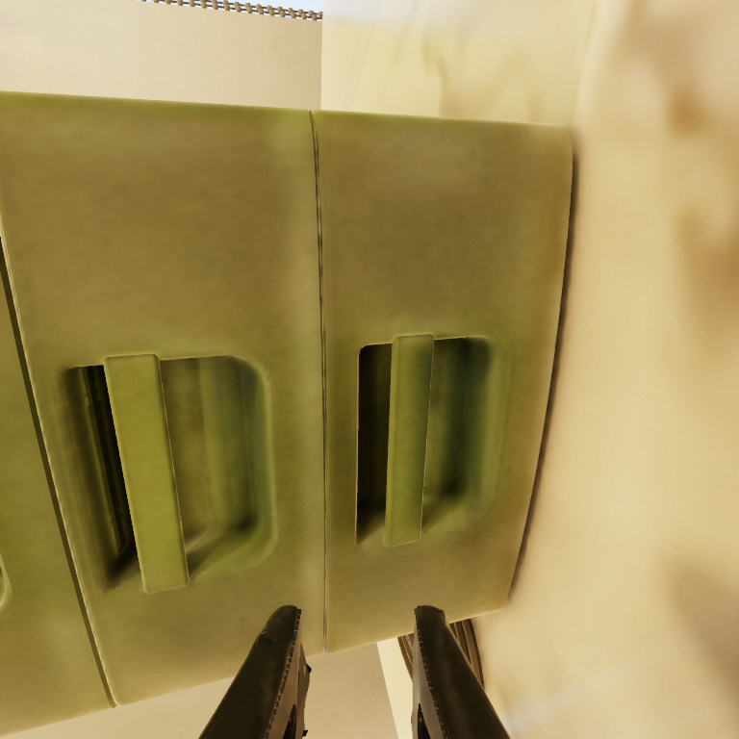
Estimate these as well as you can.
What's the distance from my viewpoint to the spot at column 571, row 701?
Close to 14.7 centimeters.
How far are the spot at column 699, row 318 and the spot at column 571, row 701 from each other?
Roughly 11.9 centimeters.
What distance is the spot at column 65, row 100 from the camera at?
About 9.3 centimeters.
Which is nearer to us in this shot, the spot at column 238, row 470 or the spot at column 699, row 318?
The spot at column 699, row 318 is in front.
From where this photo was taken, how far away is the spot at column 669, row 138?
I'd estimate 10.0 centimeters.
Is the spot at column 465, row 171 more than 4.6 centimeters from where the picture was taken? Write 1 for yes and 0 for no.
1
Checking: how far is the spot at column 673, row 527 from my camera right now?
The depth is 10.8 centimeters.
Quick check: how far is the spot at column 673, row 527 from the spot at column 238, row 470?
It comes to 10.4 centimeters.
